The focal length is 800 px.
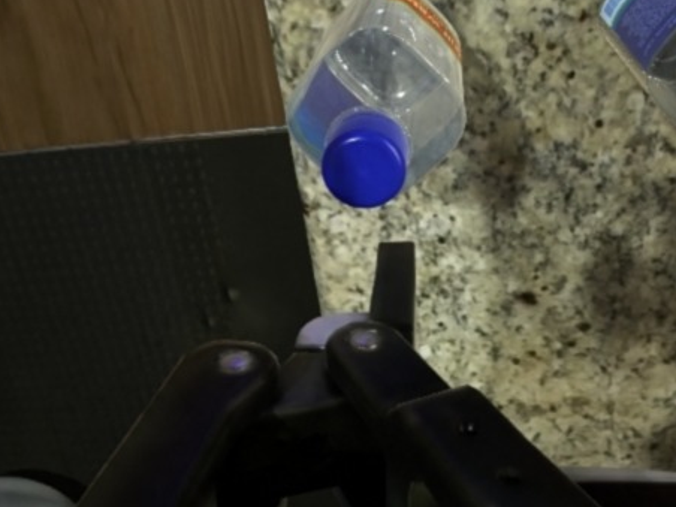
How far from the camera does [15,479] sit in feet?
5.92

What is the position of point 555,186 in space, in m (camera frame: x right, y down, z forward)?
(0.128, -0.039, 0.461)

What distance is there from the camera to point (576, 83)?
0.43 metres

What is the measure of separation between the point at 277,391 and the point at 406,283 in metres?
0.04

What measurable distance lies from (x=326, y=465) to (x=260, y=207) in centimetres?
142.4

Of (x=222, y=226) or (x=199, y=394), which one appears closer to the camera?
(x=199, y=394)

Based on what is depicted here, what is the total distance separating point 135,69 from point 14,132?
27.6cm

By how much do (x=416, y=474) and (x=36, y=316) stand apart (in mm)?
1745

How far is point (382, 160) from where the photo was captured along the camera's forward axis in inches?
10.70

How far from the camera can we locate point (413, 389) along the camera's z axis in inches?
4.21

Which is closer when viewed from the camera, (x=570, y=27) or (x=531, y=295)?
(x=570, y=27)

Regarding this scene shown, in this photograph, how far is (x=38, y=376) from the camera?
70.67 inches

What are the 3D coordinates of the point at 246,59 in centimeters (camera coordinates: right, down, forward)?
(-16.0, -34.1, 139.3)

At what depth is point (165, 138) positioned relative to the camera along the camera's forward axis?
4.863 feet

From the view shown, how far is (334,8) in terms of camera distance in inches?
16.79

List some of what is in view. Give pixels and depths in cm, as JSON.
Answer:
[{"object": "bottle", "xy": [370, 68], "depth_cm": 29.9}]

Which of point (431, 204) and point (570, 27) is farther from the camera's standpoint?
point (431, 204)

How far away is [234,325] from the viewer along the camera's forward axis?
65.80 inches
